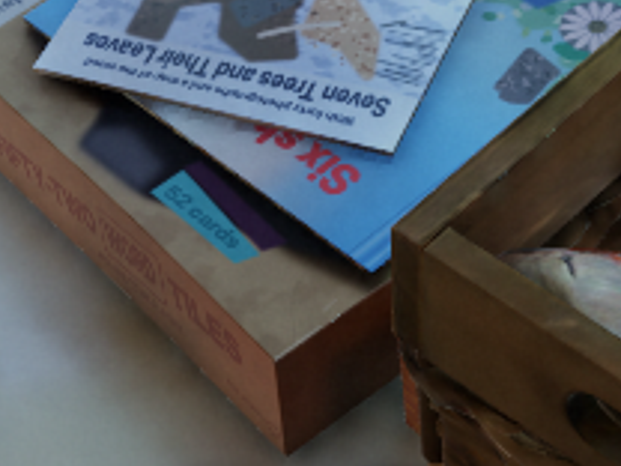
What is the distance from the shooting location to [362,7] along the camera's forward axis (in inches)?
33.90

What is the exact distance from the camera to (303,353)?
0.766 m

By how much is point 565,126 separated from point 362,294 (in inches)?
8.52

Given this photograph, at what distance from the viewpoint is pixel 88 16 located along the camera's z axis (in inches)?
34.35

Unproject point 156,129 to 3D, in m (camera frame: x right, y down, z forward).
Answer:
(-0.060, -0.040, 0.836)

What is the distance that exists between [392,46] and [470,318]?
1.034 ft

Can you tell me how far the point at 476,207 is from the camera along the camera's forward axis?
0.553m

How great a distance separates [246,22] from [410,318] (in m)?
0.317

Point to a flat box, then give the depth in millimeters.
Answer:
(276, 362), 758 millimeters

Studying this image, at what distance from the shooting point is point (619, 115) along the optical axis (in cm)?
59.1

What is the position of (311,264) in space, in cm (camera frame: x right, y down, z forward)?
(0.0, 1.1, 78.5)

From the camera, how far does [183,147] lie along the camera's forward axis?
0.829m

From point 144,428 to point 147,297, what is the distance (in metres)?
0.054

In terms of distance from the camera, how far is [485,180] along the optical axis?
554 mm

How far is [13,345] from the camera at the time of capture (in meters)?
0.845
